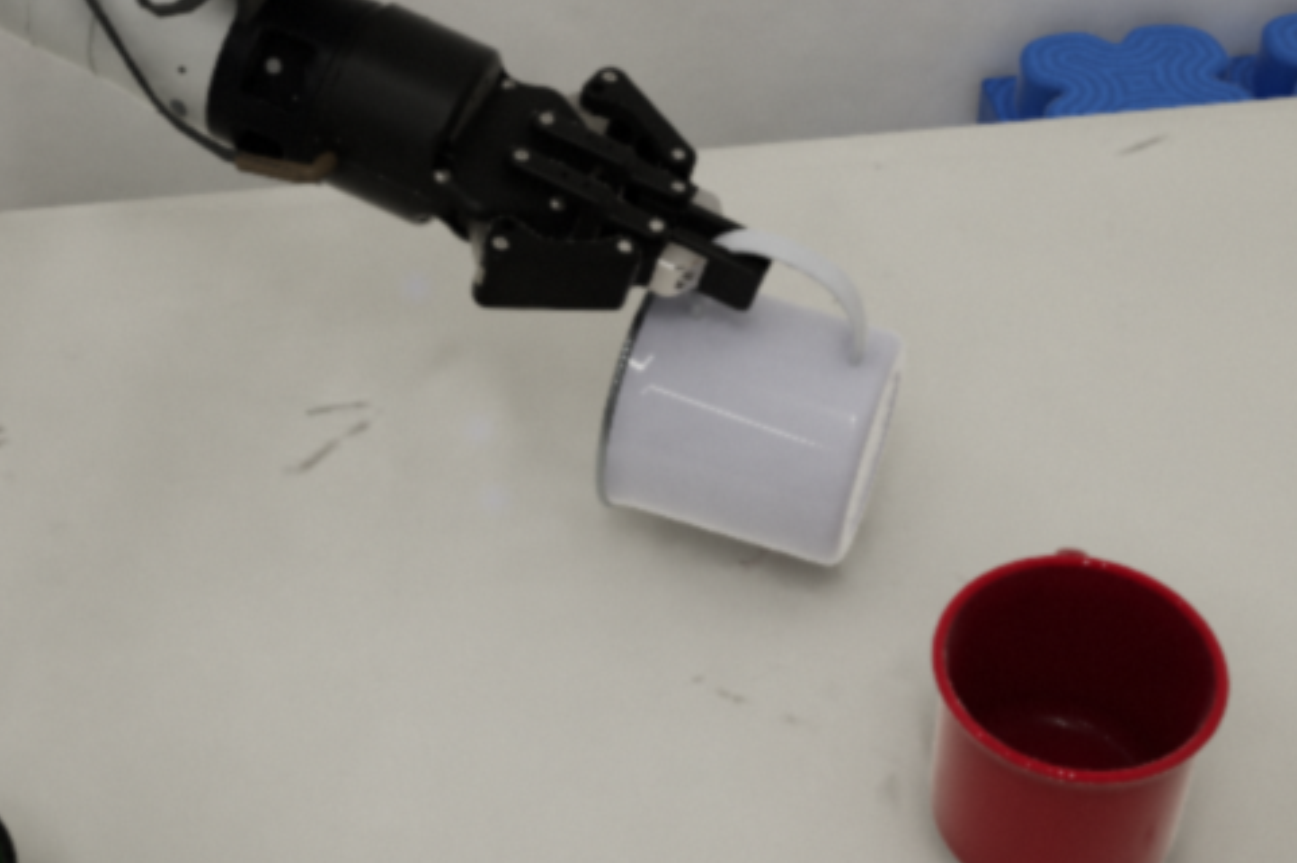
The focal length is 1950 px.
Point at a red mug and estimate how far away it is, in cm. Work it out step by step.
Location: (1034, 788)
Opposite edges: (936, 678), (1191, 780)
Span in pixels = √((1191 − 936)² + (780 − 678)²) = 275 px
True span ≈ 9.5 cm
Depth = focal length × true span ÷ span in pixels = 1950 × 9.5 ÷ 275 = 67.4 cm
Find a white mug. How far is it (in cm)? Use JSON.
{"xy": [745, 446], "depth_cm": 74.8}
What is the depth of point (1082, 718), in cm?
75.3
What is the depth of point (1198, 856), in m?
0.715
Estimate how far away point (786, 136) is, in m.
1.256
